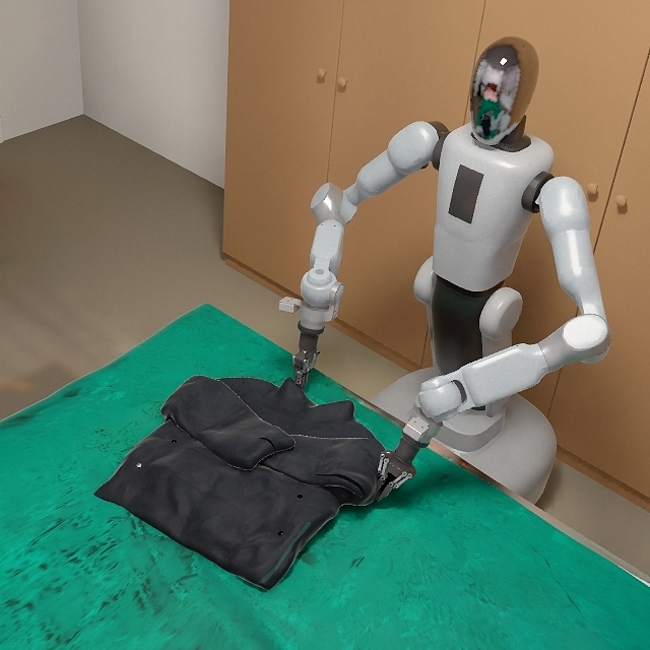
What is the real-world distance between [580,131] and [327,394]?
99.9cm

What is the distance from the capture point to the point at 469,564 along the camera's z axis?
2.315 metres

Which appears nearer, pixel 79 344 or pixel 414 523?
pixel 414 523

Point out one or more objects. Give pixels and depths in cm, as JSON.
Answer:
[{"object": "black jacket", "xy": [217, 440], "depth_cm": 249.0}]

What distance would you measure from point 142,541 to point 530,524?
2.951 feet

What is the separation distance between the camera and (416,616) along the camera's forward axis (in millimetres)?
2181

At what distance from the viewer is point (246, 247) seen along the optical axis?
4.015 m

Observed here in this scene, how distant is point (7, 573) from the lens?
2.191 metres

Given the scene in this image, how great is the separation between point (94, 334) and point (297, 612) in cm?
184.2

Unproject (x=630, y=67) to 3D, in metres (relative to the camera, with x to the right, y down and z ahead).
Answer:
(0.786, -0.663, 2.663)

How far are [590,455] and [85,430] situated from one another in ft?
5.322

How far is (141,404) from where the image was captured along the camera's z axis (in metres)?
2.626

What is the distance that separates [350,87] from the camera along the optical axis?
3.325 meters

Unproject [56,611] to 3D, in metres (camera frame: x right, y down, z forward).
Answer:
(-0.551, 0.589, 2.123)

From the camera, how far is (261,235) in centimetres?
392.4

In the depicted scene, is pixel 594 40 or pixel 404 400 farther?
pixel 404 400

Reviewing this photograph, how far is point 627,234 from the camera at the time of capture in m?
2.868

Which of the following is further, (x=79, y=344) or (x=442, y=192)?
(x=79, y=344)
